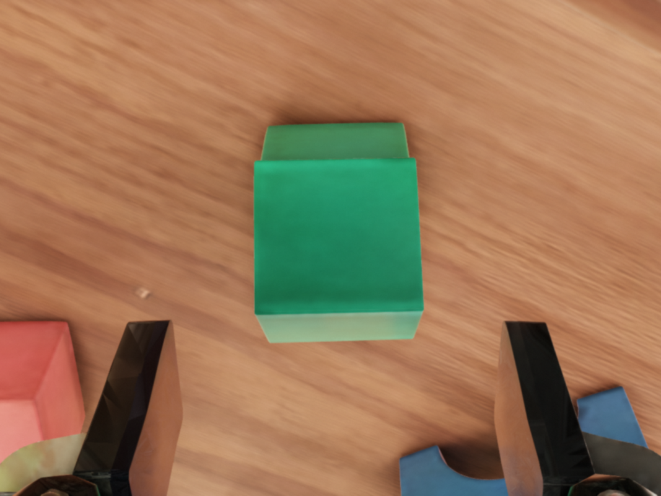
Relative to the camera, is the point at (4, 114) nearer than the green block near (354, 229)?
[a] No
[b] Yes
-> [a] No
Estimate the camera's range to the point at (382, 5).
[a] 9 cm
[b] 19 cm
-> [b] 19 cm
The point at (577, 31) is how far from the camera?
[a] 19 cm
[b] 31 cm
-> [a] 19 cm
Answer this for the image: the point at (502, 452) closer to the camera than the point at (155, 146)?
[a] No
[b] Yes
-> [b] Yes
Where along the depth axis is the point at (482, 483), counting from the camera?
[a] 22 cm
[b] 46 cm
[c] 32 cm
-> [a] 22 cm
